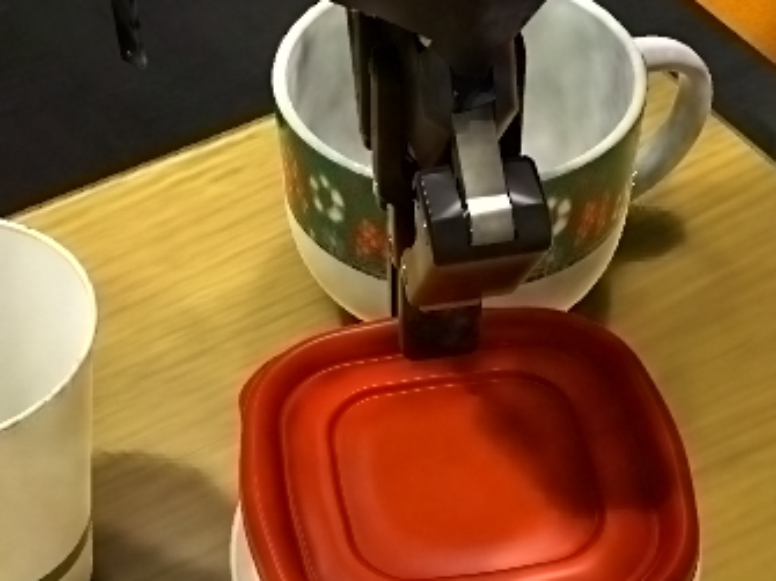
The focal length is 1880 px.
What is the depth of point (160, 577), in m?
0.579
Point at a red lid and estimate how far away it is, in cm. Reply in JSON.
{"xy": [404, 468], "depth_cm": 48.8}
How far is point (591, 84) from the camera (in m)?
0.646
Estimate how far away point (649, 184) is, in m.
0.671
